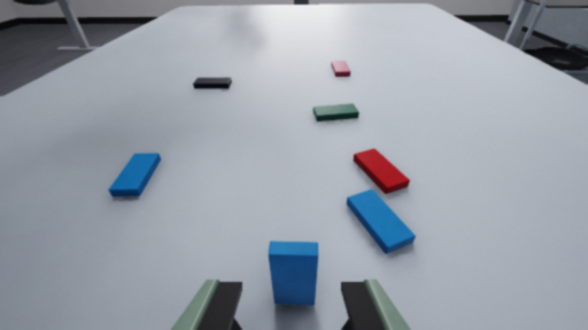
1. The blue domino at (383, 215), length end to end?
around 4.5 cm
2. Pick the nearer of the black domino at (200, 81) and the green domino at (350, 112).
the green domino
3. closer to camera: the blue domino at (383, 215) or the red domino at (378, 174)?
the blue domino
